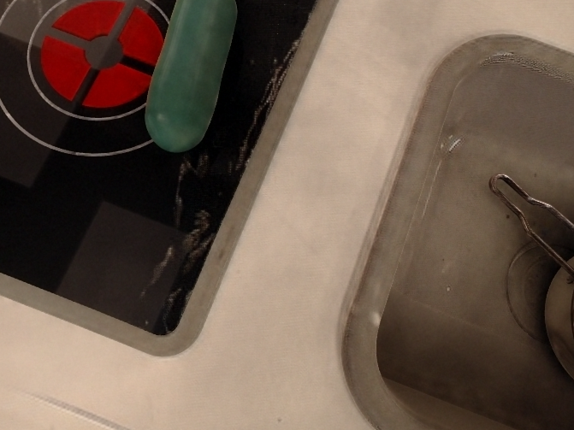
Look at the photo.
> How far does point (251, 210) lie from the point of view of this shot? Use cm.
14.7
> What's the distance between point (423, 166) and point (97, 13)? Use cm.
15.3
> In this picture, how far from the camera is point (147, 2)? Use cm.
16.1
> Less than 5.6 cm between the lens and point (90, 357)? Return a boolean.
false
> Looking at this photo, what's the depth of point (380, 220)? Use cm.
14.5
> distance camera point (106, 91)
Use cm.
15.2
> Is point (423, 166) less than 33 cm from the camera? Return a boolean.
true
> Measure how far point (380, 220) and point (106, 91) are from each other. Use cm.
12.4
